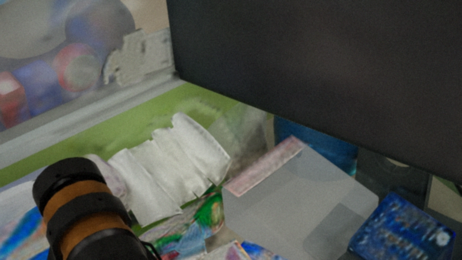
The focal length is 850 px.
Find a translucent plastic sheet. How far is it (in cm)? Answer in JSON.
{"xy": [300, 213], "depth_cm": 104.3}
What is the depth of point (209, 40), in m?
1.01
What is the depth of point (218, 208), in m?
1.07
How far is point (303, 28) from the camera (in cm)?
91.1
